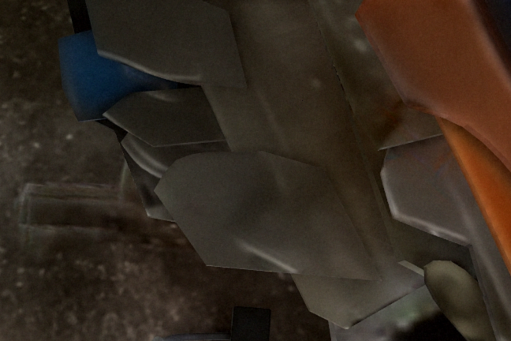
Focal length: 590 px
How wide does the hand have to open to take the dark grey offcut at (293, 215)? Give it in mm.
I'd say 63 millimetres.
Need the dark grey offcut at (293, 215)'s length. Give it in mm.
102 millimetres, roughly.
